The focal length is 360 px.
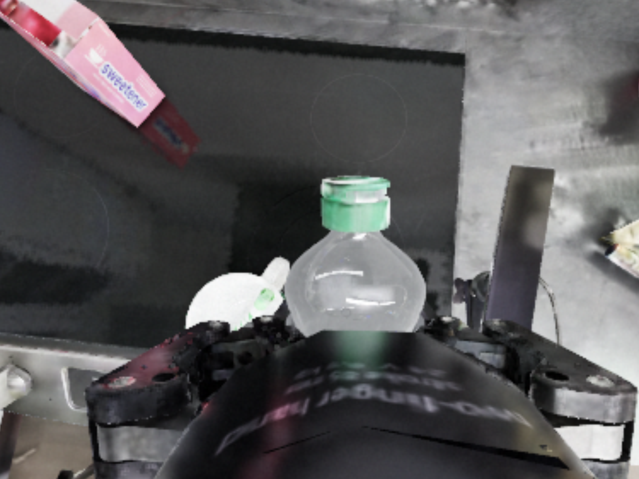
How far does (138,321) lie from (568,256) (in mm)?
631

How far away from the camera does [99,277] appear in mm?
550

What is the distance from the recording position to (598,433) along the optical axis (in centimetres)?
8.1

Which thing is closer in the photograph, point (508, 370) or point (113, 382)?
point (113, 382)

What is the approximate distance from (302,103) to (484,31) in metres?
0.325

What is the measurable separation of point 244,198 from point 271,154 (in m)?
0.081

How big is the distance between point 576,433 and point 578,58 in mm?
695

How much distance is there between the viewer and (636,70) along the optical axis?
0.557m

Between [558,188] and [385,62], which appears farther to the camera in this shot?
[385,62]

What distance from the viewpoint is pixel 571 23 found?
0.554 m

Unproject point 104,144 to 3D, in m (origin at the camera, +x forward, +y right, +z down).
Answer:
(0.598, -0.328, -0.144)

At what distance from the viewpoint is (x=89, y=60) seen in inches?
18.91

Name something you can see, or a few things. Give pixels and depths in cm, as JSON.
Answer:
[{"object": "pink sweetener box", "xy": [126, 80], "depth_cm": 53.8}]

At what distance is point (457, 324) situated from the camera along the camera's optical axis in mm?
133

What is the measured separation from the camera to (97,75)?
1.640 feet

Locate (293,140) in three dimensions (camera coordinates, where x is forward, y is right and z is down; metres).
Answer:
(0.572, -0.036, -0.149)

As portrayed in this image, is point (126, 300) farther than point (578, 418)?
Yes

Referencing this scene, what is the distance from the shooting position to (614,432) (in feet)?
0.263
